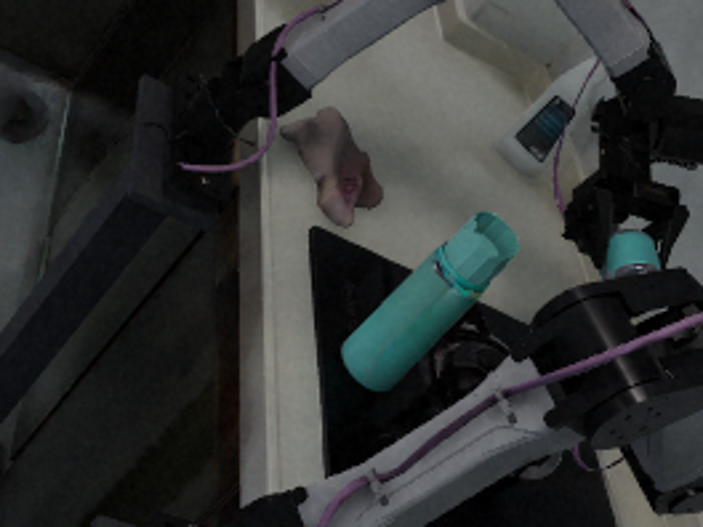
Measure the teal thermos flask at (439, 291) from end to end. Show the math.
Actual size ≈ 23.1 cm
Endpoints: (354, 377), (508, 223)
Apparent size = √((508 − 354)² + (377 − 223)²) = 218 px
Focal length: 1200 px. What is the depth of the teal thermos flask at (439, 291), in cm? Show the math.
Depth = focal length × actual size / apparent size = 1200 × 23.1 / 218 = 127.2 cm
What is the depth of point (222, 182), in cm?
129.2
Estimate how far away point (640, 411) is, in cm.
75.6
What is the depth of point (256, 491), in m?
1.10
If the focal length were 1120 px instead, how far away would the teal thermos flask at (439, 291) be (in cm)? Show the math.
Depth = focal length × actual size / apparent size = 1120 × 23.1 / 218 = 118.7 cm
